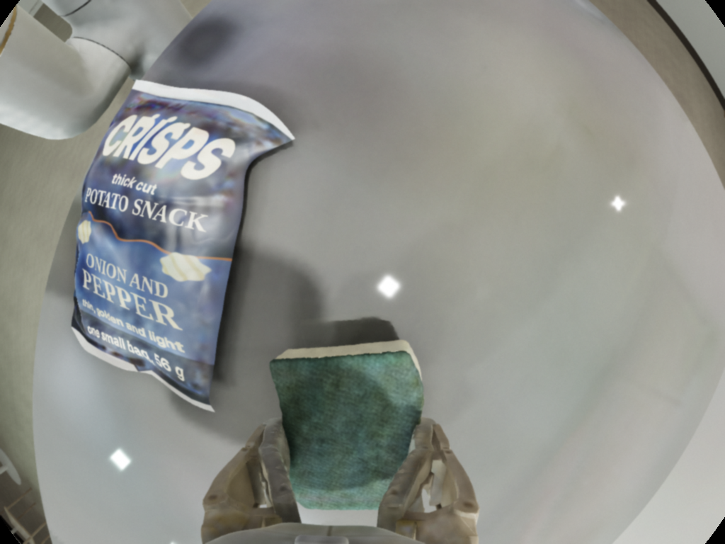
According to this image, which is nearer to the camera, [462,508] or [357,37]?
[462,508]

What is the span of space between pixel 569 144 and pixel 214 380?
1.098 ft

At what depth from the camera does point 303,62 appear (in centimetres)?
18.0

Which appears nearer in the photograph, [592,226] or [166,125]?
[166,125]

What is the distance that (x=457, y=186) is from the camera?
192 mm

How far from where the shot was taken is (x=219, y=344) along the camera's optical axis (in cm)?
19.0

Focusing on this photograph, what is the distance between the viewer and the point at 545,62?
18.9cm

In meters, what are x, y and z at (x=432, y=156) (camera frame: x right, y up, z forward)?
(0.047, 0.078, 0.189)

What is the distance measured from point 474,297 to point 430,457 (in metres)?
0.12

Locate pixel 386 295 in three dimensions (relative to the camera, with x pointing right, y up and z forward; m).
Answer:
(0.016, -0.015, 0.194)

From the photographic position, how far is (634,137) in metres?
0.20

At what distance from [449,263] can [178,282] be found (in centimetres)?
17.2

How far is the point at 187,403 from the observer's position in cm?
19.1

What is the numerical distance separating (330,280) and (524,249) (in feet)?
0.46

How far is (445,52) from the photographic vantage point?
185 millimetres

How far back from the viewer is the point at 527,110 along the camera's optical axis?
0.626ft

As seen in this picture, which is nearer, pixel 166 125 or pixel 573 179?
pixel 166 125
